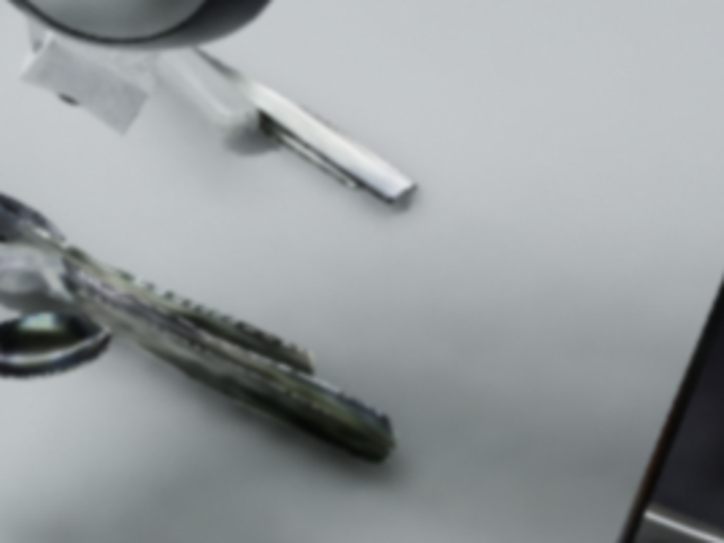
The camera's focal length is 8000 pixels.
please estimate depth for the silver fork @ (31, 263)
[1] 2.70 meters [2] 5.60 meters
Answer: [1] 2.70 meters
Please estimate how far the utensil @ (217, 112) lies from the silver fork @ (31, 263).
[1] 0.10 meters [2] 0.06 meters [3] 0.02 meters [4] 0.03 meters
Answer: [1] 0.10 meters
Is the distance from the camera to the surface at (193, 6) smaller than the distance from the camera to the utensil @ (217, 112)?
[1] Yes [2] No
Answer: [1] Yes
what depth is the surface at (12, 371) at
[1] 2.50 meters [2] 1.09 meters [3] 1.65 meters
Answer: [1] 2.50 meters
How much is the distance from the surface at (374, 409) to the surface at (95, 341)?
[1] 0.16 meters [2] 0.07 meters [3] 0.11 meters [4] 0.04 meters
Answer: [1] 0.16 meters
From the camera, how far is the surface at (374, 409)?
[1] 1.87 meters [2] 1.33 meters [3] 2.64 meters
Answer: [3] 2.64 meters
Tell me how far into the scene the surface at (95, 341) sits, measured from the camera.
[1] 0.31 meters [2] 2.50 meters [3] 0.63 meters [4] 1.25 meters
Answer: [2] 2.50 meters
